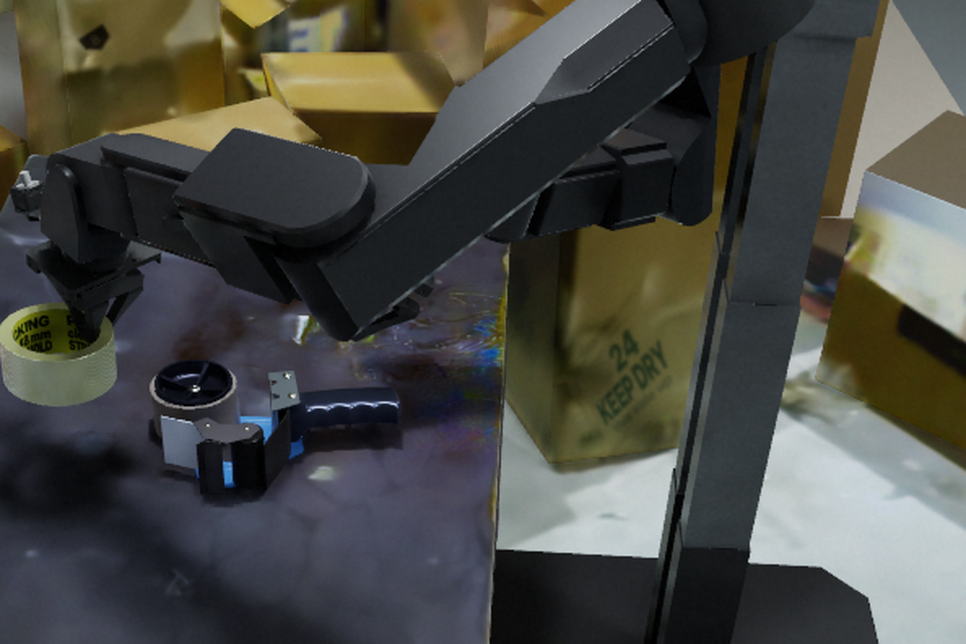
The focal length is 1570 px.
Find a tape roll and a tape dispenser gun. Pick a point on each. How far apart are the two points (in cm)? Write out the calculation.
Tape roll: at (38, 343), depth ≈ 146.4 cm
Tape dispenser gun: at (202, 452), depth ≈ 148.0 cm
Offset in the image plane ≈ 18.0 cm
Depth offset = 148.0 - 146.4 = 1.6 cm
Total distance = √(offset in the image plane² + depth offset²) = √(18.0² + 1.6²) = 18.1 cm
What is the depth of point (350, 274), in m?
1.11
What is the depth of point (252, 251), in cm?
115.5
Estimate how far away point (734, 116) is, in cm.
244.5
